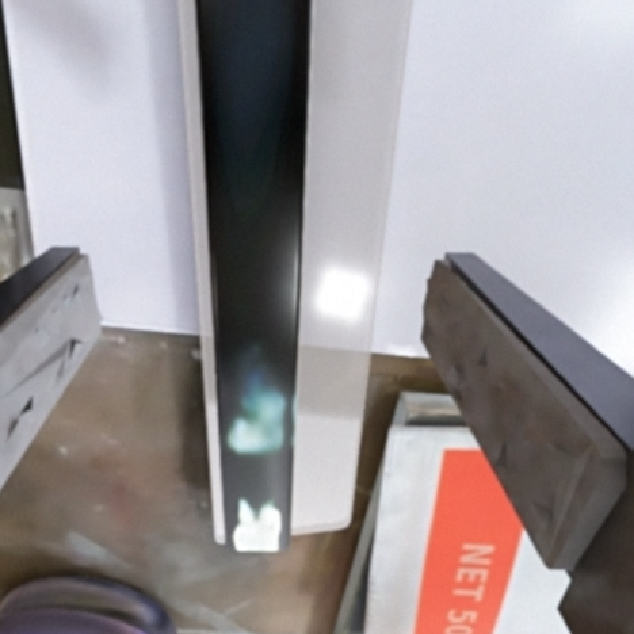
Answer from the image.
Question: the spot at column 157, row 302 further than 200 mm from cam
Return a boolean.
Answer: False

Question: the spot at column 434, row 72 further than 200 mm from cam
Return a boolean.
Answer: False

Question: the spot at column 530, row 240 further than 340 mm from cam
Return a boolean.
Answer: False

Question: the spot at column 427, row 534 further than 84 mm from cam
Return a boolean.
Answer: True

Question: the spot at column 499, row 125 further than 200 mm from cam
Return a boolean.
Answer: False

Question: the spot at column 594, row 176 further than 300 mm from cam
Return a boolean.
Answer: False

